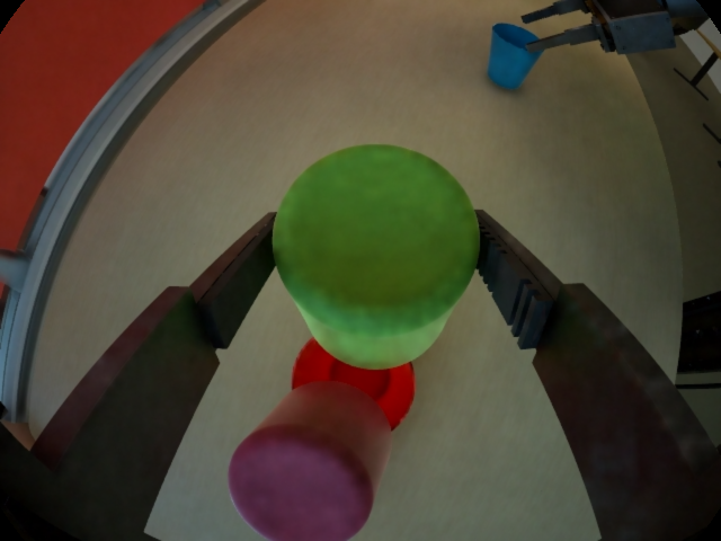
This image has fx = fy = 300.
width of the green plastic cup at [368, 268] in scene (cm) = 5.2
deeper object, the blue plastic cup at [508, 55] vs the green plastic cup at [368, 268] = blue plastic cup
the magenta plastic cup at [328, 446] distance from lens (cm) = 8.8
